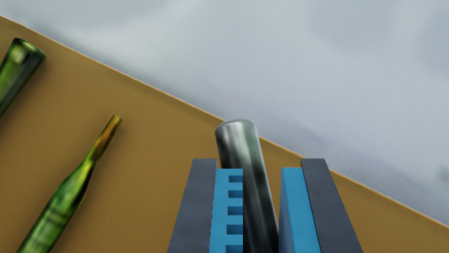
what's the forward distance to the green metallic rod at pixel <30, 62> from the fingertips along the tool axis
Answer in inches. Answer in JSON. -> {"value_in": 3}
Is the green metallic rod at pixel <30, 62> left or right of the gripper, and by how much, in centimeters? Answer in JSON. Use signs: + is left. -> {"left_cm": 6}
